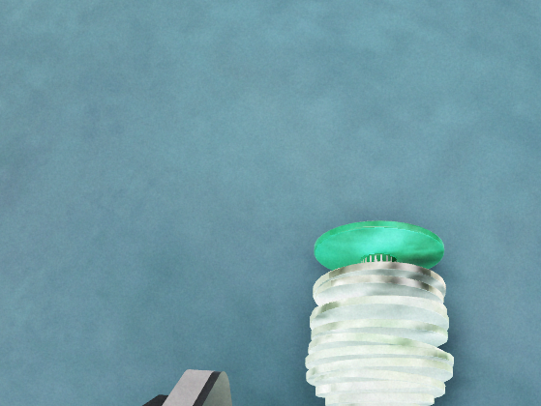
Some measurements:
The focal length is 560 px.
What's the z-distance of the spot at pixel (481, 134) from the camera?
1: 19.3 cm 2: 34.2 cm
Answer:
1
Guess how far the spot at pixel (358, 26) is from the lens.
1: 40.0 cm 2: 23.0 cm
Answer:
2
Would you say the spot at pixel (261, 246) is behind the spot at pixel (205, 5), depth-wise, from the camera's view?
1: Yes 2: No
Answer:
2
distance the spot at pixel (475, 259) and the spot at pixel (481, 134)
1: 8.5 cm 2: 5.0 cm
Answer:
2
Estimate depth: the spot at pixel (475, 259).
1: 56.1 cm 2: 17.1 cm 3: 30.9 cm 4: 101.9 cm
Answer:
2
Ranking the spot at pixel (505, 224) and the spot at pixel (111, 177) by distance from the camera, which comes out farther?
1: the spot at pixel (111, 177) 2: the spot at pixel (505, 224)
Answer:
1
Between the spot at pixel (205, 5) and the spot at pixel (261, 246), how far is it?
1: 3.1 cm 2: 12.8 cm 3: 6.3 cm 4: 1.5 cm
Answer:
2
